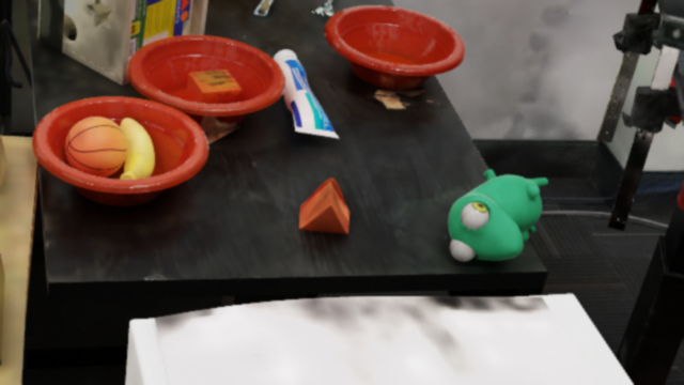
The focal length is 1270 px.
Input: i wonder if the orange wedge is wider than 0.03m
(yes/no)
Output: yes
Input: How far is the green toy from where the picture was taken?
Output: roughly 1.25m
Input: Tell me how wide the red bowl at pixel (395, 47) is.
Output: roughly 0.17m
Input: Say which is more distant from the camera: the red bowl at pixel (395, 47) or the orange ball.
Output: the red bowl
